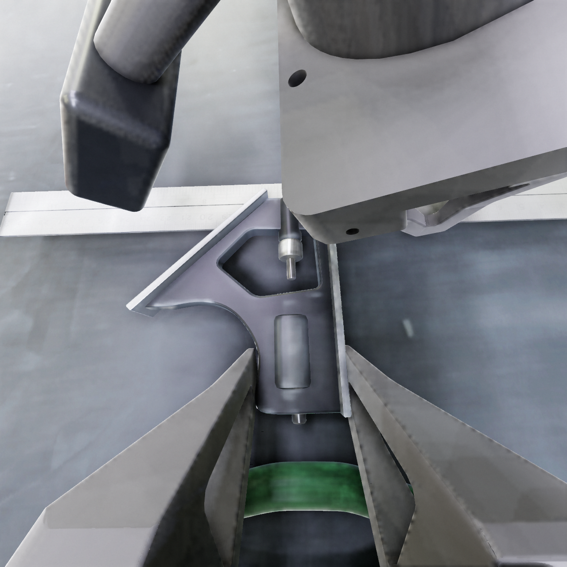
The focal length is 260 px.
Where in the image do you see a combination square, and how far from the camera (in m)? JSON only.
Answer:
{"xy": [309, 348], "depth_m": 0.105}

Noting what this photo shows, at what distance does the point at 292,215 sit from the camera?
0.121 metres

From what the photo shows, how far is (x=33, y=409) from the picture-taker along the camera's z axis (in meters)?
0.121

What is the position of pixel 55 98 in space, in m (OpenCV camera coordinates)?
(-0.157, -0.127, 0.179)

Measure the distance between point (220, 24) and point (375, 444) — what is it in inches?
11.29

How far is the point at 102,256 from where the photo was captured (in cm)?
14.3

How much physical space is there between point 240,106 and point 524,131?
7.25 inches

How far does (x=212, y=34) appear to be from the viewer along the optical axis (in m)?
0.197

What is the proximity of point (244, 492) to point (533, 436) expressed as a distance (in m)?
0.127

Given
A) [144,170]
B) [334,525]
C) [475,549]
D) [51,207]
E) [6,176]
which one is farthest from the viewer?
[6,176]

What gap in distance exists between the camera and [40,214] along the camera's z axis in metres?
0.129

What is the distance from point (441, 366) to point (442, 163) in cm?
11.8

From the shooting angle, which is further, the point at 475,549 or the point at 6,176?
the point at 6,176

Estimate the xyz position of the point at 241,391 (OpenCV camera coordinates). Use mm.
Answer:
(-13, 34, 82)

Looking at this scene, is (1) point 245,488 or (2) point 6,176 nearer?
(1) point 245,488

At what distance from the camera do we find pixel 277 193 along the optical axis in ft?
0.426

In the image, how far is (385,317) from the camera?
0.132 metres

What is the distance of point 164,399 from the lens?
0.398ft
